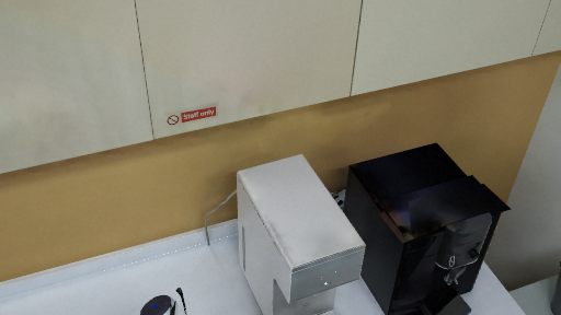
[request] Range to pixel [96, 233], in metres?
[reply] 1.70 m
[request] Need the farther of the grey water dispenser at pixel [272, 268] and pixel [18, 272] from the camera.
[reply] pixel [18, 272]
[request] I'd like the distance from the camera to pixel [236, 18]. (in metres)
[reply] 1.07 m
[request] Out of pixel [290, 255] and pixel [290, 10], which is closer in?
[reply] pixel [290, 10]
[request] Is pixel [301, 141] out past 0.7 m from the camera?
[reply] yes
[request] Guess how far pixel [193, 168] is from the lens. (in metres)
[reply] 1.68 m
